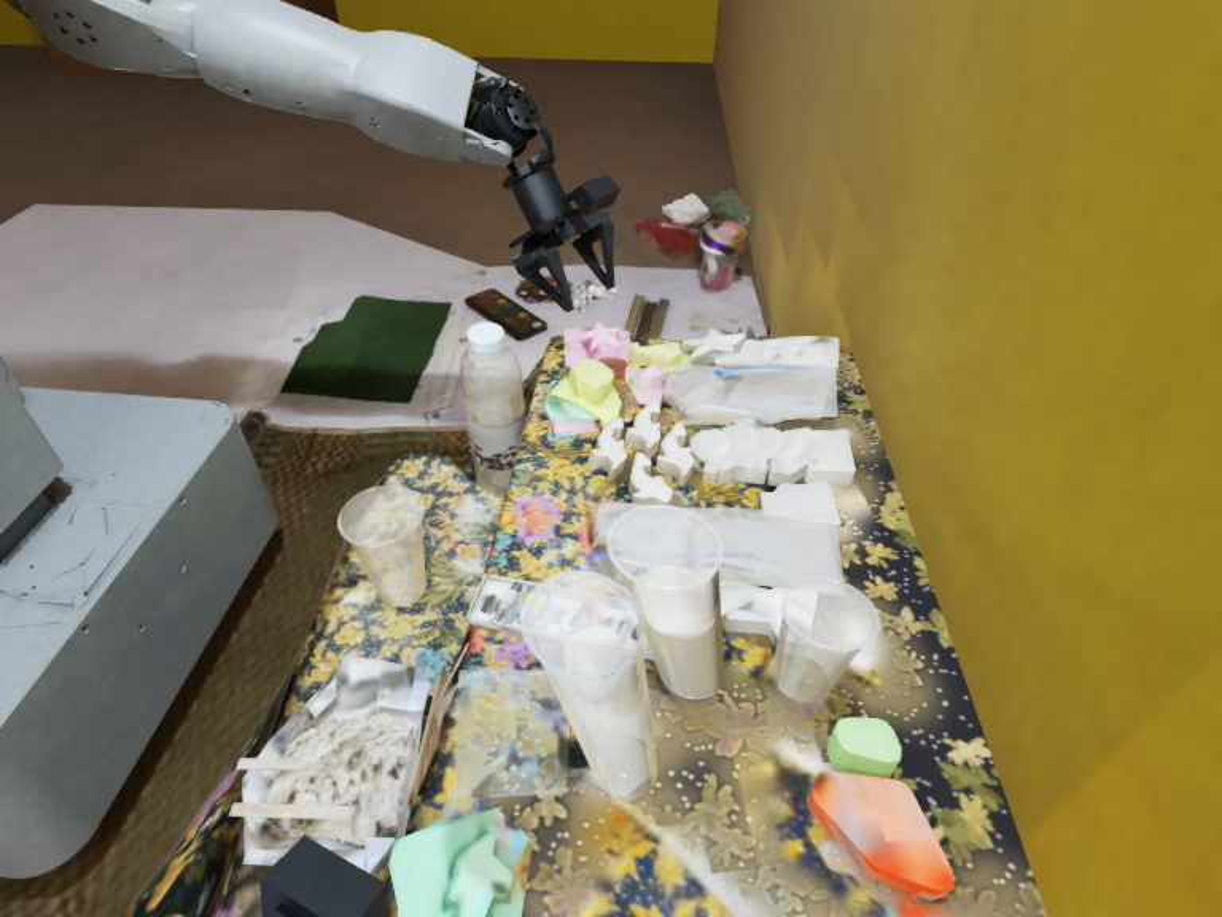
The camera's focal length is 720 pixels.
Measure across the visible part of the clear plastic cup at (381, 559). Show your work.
Actual span ≈ 12.5 cm
Edge pixels: (380, 485), (382, 601)
Apparent span = sqrt((382 - 380)^2 + (601 - 485)^2) = 116 px
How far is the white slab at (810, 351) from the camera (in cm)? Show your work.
Actual span ≈ 9.0 cm
Edge pixels: (764, 343), (838, 356)
Apparent span = sqrt((838 - 764)^2 + (356 - 343)^2) = 75 px
Distance from the camera = focal length * actual span / apparent span = 720 * 9.0 / 75 = 86.4 cm
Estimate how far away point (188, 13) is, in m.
0.72
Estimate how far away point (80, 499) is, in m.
0.80
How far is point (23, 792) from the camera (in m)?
0.63
